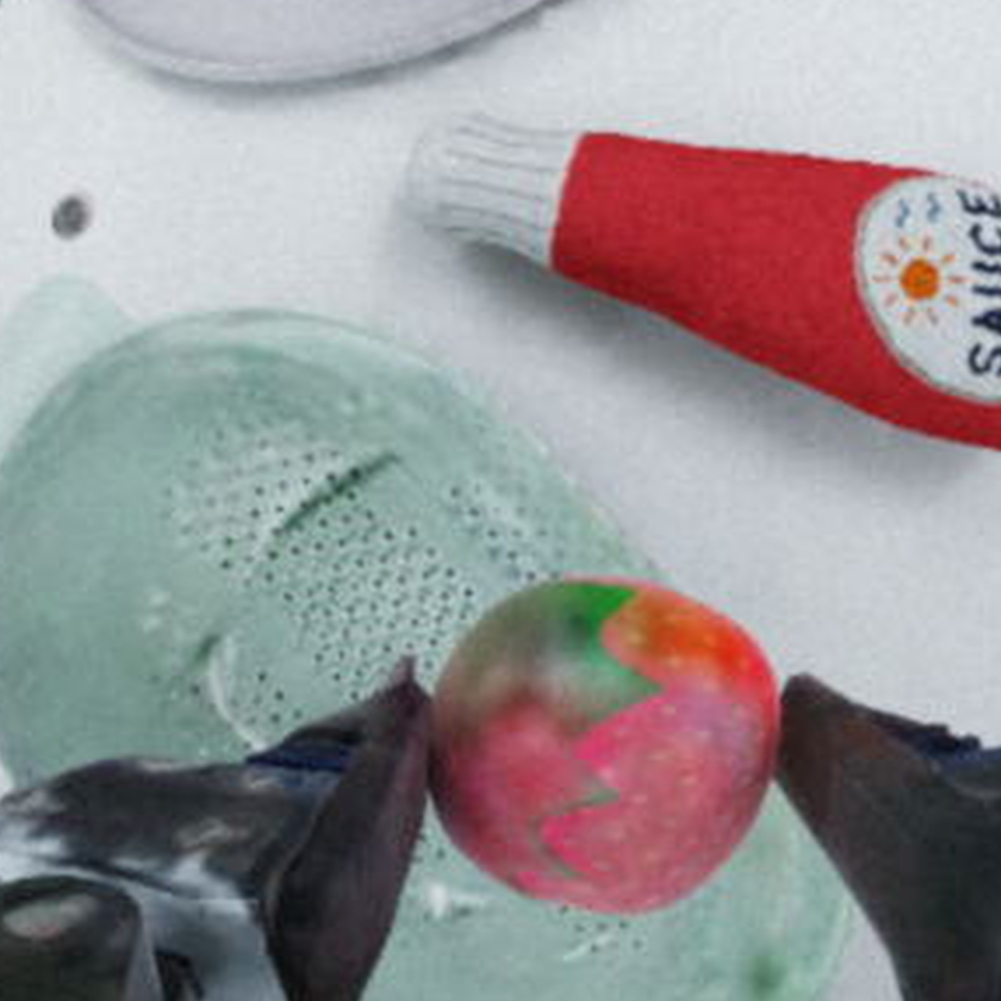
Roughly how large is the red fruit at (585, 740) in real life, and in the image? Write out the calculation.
Actual span ≈ 4.6 cm
Edges: (427, 711), (772, 775)
Span in the image = √((772 - 427)² + (775 - 711)²) = 351 px
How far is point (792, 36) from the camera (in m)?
0.24
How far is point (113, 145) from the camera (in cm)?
24.2
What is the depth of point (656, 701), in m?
0.09
